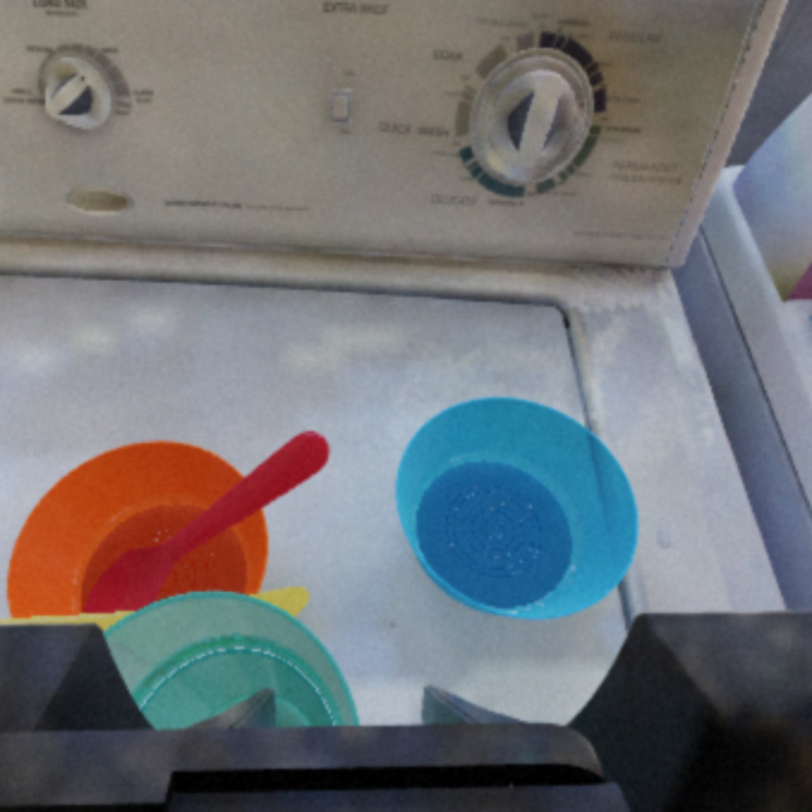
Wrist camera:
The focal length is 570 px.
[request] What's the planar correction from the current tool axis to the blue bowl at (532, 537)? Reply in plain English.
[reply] Go 10.9 centimetres to the right and 6.1 centimetres down.
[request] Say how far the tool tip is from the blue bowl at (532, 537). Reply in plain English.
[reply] 20.0 centimetres.
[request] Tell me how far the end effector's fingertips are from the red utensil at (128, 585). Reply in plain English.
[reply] 18.4 centimetres in a straight line.
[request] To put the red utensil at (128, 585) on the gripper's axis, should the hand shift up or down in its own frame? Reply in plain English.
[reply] In the gripper frame, the vertical direction toward the red utensil at (128, 585) is down.
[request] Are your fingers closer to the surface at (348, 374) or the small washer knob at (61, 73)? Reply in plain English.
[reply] The surface at (348, 374) is nearer.
